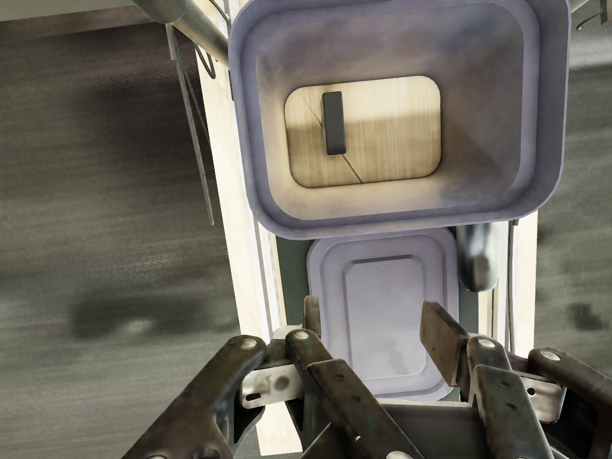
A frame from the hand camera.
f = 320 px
<question>If I'm looking through this camera, how far away is the black box seen at <335, 109>?
A) 92.2 cm
B) 50.9 cm</question>
<answer>B) 50.9 cm</answer>
<question>nearer the camera? the surface at <453, 107> or the surface at <601, 113>
A) the surface at <453, 107>
B) the surface at <601, 113></question>
<answer>A) the surface at <453, 107></answer>
<question>Estimate the distance from the camera to the tote box seen at <470, 51>.
A) 46.7 cm
B) 27.2 cm</question>
<answer>A) 46.7 cm</answer>
<question>Say the depth of the surface at <23, 344>.
A) 145.6 cm
B) 94.1 cm</question>
<answer>A) 145.6 cm</answer>
<question>distance from camera to the surface at <383, 422>?
A) 13.9 cm
B) 27.2 cm
C) 7.1 cm
D) 53.5 cm</question>
<answer>C) 7.1 cm</answer>
